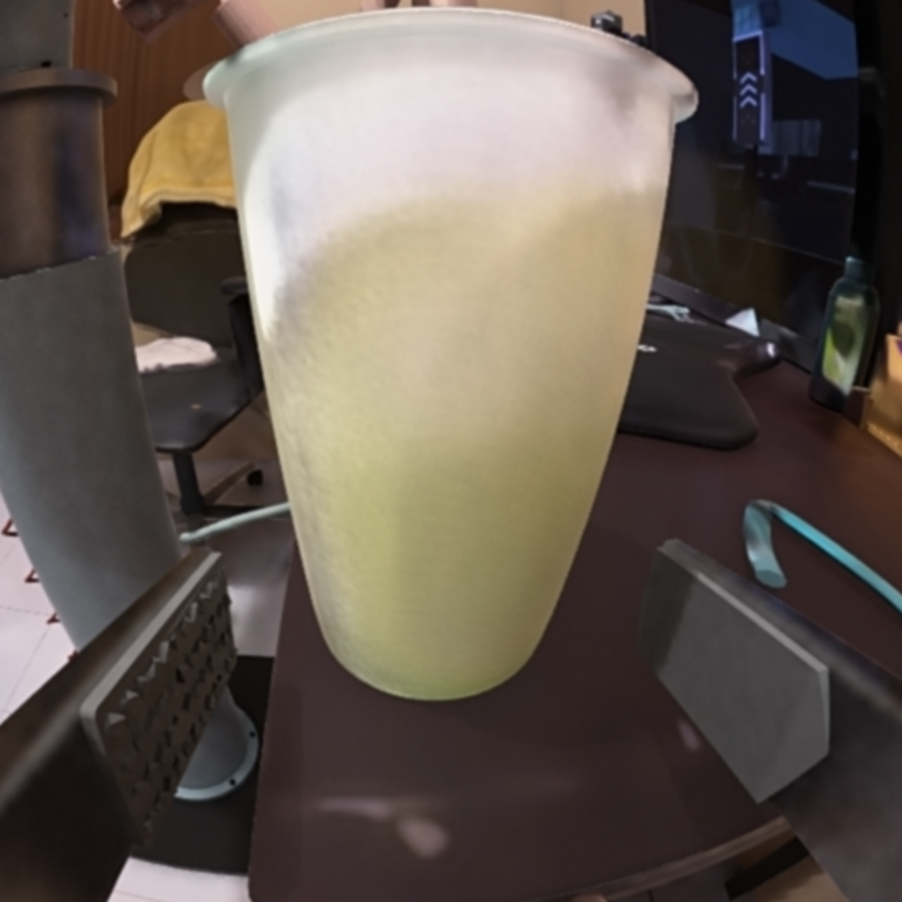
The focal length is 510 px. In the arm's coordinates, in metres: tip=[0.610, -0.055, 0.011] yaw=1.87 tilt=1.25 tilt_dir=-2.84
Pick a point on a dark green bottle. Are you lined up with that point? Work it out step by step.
Dark green bottle: at (848, 326)
Spot straight below the gripper: (438, 696)
Offset right in the picture ≈ 0.285 m
Offset up in the picture ≈ 0.167 m
Picture right, in the arm's axes = (cos(yaw), sin(yaw)) = (cos(1.87), sin(1.87)) = (-0.295, 0.956)
Picture up, in the arm's axes = (-sin(yaw), cos(yaw)) = (-0.956, -0.295)
Move = offset right × picture right + offset up × picture up = 0.285 × (-0.295, 0.956) + 0.167 × (-0.956, -0.295) = (-0.244, 0.223) m
Goal = tip + move = (0.610, -0.055) + (-0.244, 0.223) = (0.366, 0.168) m
Distance to move = √((-0.244)² + 0.223²) = 0.331 m
Lined up (within 0.02 m)? 0.331 ≥ 0.02, so no
